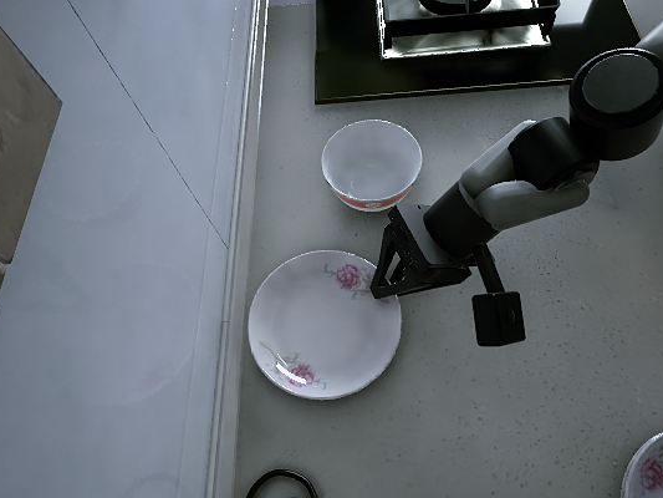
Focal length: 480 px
The white flower plate at pixel [331, 357] has a depth from the camera of 47 centimetres.
Between the point at [363, 466] and the black kitchen equipment at pixel [544, 10], the object deeper in the scene is the black kitchen equipment at pixel [544, 10].
Seen from the camera, the black power cord at pixel [289, 474] lies at a depth of 43 centimetres.
distance from the white flower plate at pixel [331, 357] to the point at [363, 466] is roughly 10 centimetres
The point at [408, 122] appears at a camera distance of 61 centimetres.
